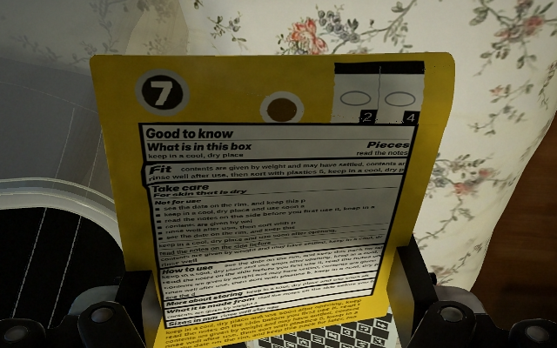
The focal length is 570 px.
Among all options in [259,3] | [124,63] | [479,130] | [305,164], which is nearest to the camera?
[124,63]

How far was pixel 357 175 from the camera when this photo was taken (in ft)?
0.46

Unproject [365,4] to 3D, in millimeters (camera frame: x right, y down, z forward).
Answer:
(65, -126, 423)

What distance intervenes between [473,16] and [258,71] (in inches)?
13.92

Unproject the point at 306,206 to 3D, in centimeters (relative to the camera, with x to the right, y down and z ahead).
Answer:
(0.7, 0.8, 14.5)

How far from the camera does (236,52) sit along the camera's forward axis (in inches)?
18.36

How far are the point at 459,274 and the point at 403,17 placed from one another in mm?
376

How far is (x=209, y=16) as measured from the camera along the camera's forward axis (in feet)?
1.49

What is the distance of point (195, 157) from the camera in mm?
130

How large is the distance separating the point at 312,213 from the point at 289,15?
31.7 centimetres

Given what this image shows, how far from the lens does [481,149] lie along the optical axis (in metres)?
0.52

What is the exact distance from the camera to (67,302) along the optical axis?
385 millimetres

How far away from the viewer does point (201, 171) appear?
13.3cm

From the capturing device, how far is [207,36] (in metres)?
0.47

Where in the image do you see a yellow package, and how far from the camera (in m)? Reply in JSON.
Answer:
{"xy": [271, 193], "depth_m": 0.140}

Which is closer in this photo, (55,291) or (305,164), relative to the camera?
(305,164)

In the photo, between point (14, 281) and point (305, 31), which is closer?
point (14, 281)

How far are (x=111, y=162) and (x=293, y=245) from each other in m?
0.06
